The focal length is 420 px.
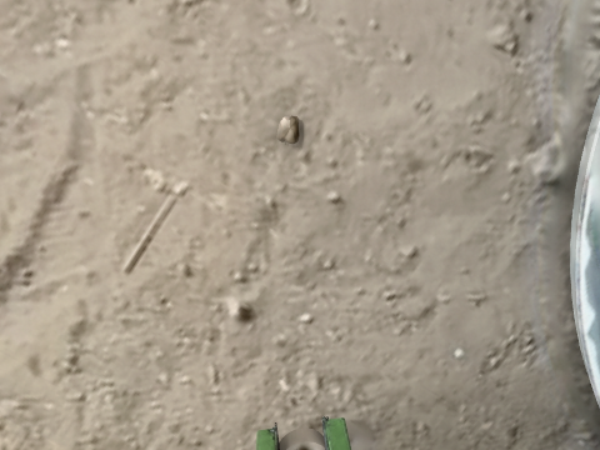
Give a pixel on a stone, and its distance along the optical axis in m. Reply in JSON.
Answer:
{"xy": [291, 123], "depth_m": 0.170}

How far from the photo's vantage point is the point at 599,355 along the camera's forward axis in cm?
18.4

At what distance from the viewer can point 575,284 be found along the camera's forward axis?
178 mm

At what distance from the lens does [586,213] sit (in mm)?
172

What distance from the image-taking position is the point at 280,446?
0.472ft

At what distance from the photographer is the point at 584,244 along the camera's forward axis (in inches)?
6.85

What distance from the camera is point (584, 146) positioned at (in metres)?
0.177

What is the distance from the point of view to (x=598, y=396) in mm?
187

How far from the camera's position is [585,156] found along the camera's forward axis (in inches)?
6.84
